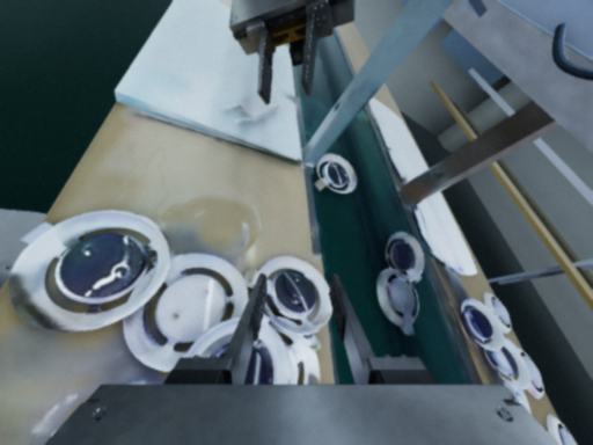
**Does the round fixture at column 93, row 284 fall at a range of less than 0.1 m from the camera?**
No.

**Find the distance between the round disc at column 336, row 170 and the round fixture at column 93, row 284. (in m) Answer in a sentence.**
Between the round disc at column 336, row 170 and the round fixture at column 93, row 284, the distance is 0.538 m.

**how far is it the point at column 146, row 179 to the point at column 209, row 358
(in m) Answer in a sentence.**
Measured point to point, the point at column 146, row 179 and the point at column 209, row 358 are 0.328 m apart.

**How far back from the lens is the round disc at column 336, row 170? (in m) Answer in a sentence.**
The camera is separated from the round disc at column 336, row 170 by 0.579 m.

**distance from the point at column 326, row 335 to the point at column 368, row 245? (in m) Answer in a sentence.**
Measured point to point, the point at column 326, row 335 and the point at column 368, row 245 are 0.279 m apart.

